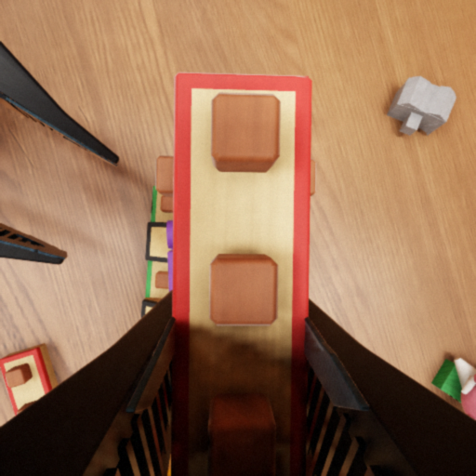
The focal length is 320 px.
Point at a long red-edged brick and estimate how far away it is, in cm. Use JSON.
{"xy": [218, 128], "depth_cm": 6.0}
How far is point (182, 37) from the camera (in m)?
0.29
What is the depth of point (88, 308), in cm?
28.1
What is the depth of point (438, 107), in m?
0.28
